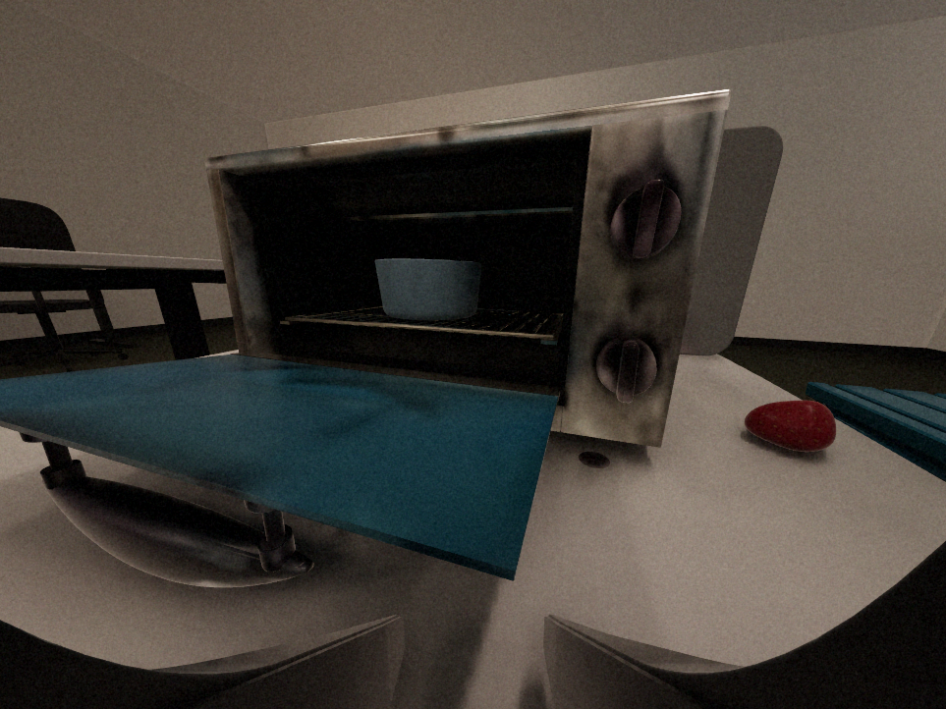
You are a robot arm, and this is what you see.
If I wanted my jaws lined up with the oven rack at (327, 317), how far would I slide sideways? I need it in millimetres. 161 to the left
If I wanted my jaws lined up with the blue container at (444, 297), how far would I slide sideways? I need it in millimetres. 36 to the left
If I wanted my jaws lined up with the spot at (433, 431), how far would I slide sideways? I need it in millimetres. 18 to the left
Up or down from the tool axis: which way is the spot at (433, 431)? up
